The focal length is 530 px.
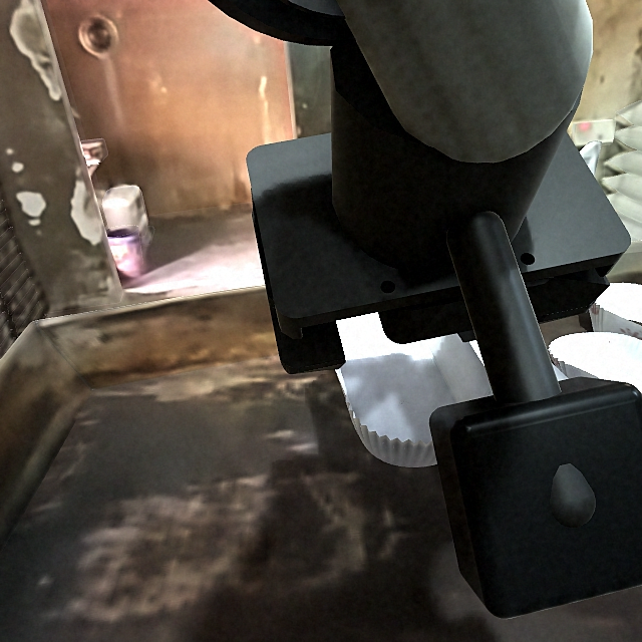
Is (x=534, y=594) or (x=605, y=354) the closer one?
(x=534, y=594)

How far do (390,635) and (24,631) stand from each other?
0.559ft

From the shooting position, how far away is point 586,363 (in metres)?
0.37

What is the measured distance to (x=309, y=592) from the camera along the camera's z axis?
0.25 meters

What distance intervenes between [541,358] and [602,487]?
28mm

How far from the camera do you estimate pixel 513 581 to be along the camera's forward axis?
4.16 inches

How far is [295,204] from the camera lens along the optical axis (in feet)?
0.52

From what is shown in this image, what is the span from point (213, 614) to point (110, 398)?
222mm

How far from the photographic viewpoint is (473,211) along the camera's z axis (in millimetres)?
123

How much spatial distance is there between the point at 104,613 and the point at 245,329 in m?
0.23

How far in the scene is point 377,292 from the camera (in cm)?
14.4

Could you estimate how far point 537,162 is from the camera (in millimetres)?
116

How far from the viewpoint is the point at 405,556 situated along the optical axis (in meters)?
0.26

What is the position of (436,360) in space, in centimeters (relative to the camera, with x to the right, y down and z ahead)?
(5.8, 2.0, 26.6)

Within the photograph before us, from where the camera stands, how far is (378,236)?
0.457 feet

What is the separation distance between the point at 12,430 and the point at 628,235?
350mm

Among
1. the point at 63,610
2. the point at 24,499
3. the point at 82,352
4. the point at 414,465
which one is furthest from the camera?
the point at 82,352

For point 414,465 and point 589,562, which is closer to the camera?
point 589,562

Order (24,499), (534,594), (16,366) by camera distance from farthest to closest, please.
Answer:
1. (16,366)
2. (24,499)
3. (534,594)

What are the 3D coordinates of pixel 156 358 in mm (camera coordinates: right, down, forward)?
(-133, 31, 431)

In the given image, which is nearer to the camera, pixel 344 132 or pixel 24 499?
pixel 344 132

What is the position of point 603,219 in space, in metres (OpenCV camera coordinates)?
(0.081, -0.029, 0.153)

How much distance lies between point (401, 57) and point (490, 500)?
0.270 ft
